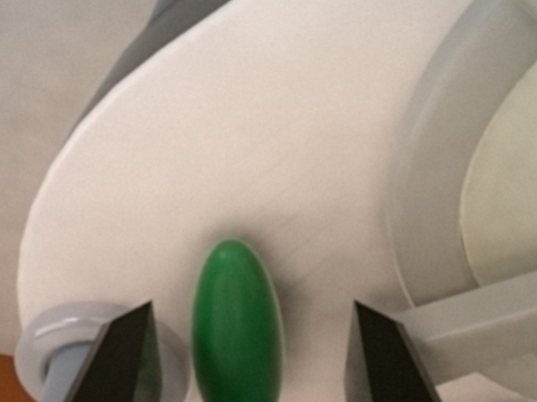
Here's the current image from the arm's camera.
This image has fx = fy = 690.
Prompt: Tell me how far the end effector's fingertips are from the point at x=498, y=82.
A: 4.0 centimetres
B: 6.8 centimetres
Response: B: 6.8 centimetres

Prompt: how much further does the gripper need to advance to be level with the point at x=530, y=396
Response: 0.5 centimetres

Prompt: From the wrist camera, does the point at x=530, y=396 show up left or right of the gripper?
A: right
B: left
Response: A: right

